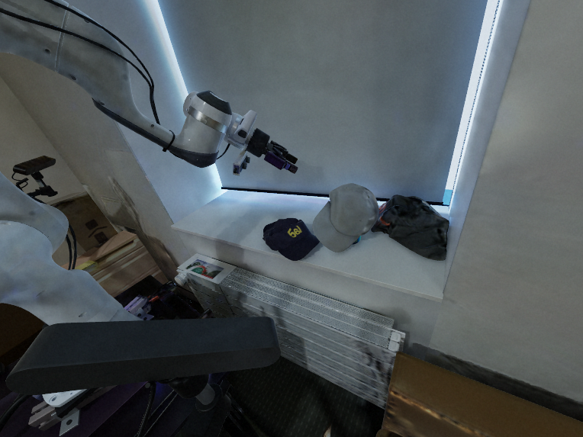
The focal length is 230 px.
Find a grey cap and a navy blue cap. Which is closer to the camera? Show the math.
Grey cap: pixel (340, 231), depth ≈ 78.3 cm
Navy blue cap: pixel (296, 232), depth ≈ 86.2 cm
Depths: 78.3 < 86.2
Answer: grey cap
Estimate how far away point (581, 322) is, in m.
0.493
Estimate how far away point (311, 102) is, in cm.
89.1
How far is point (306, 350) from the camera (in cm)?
96.4
